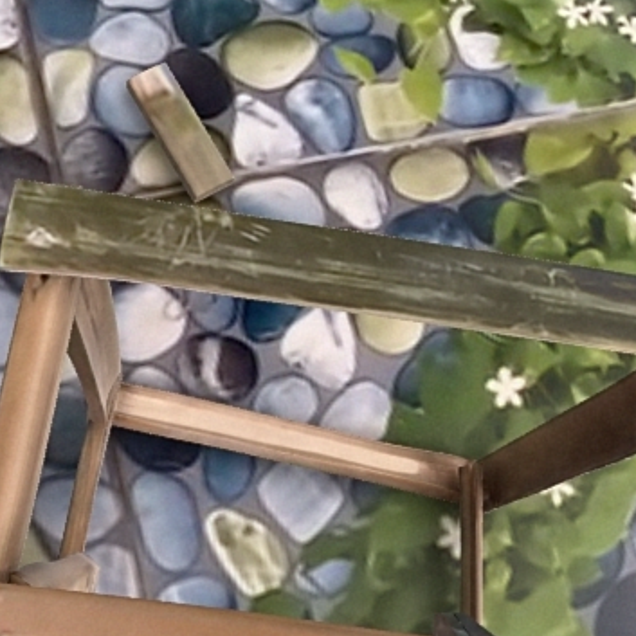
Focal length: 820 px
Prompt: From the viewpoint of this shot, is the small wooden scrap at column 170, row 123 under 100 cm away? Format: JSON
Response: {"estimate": true}

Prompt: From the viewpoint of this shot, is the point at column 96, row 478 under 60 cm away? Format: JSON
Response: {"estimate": true}

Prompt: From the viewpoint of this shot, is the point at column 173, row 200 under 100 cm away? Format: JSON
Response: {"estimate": true}

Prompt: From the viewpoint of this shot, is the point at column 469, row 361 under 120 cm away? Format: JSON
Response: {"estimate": true}

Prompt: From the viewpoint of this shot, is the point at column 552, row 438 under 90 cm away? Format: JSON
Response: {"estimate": true}

